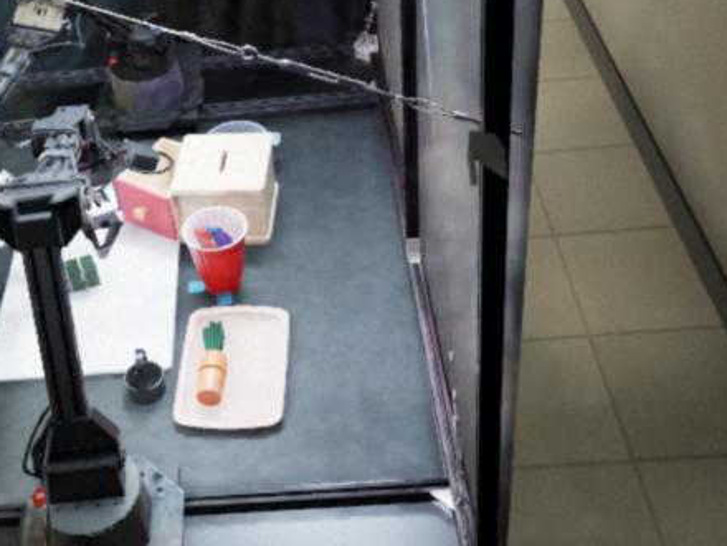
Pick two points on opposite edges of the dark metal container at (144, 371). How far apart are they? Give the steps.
True size: about 7.6 cm
Opposite edges: (144, 349), (144, 405)
Size in the image = 405 - 349 = 56 px
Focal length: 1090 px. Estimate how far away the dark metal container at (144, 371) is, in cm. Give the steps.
Depth = focal length * true size / size in the image = 1090 * 7.6 / 56 = 147.9 cm
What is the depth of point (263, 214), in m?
1.717
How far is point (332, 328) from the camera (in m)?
1.582
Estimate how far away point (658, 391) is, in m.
2.347
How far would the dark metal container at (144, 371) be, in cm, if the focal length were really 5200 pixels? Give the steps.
Depth = focal length * true size / size in the image = 5200 * 7.6 / 56 = 705.7 cm
